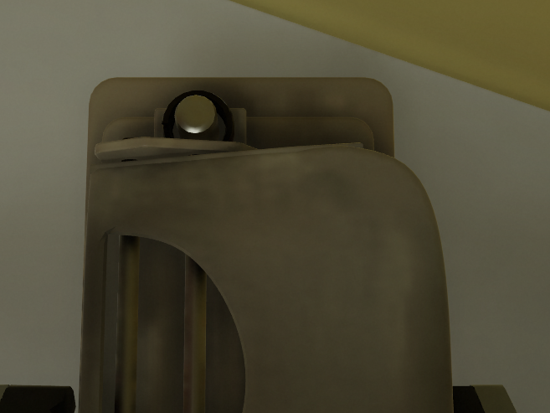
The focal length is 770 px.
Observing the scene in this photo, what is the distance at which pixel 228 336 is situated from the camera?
0.416 ft

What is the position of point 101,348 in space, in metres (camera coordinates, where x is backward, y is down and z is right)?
(-0.110, 0.020, -0.025)

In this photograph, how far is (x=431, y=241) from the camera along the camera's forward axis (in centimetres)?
10.1

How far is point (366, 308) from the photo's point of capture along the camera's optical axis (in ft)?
0.33

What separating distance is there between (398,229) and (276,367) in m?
0.02

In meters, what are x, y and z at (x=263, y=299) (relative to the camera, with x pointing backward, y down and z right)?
(-0.103, 0.012, -0.002)

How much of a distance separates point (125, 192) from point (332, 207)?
0.03 m

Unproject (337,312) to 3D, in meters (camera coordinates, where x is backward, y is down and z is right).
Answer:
(-0.100, 0.014, 0.008)

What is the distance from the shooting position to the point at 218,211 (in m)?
0.11

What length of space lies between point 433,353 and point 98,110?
0.07m

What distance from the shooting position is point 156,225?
0.362 feet

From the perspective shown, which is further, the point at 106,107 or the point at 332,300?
the point at 106,107

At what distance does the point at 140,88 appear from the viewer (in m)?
0.14

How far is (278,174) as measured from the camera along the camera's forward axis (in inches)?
4.22

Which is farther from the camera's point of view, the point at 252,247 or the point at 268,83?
the point at 268,83

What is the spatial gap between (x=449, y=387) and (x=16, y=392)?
0.07 m

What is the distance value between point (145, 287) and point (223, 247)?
0.03 m

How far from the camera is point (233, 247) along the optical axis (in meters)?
0.11

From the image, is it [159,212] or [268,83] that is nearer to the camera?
[159,212]

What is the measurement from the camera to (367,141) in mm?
134

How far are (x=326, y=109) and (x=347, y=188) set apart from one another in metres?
0.04
